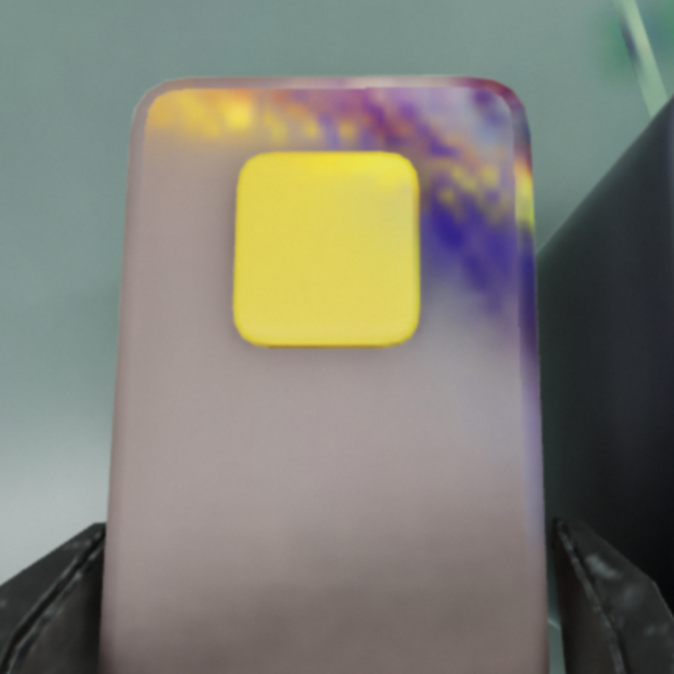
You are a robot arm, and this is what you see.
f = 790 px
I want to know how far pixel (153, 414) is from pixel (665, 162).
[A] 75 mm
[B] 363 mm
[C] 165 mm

[A] 75 mm

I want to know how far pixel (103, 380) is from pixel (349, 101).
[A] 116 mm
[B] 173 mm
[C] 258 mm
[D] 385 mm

[A] 116 mm

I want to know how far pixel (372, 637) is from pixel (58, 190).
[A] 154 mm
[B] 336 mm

[A] 154 mm

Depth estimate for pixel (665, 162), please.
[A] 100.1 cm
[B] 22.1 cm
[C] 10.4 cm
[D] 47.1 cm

[C] 10.4 cm

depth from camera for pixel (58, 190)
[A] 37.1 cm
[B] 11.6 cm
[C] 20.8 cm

[C] 20.8 cm

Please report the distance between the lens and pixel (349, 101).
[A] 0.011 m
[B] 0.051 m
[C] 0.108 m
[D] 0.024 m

[C] 0.108 m

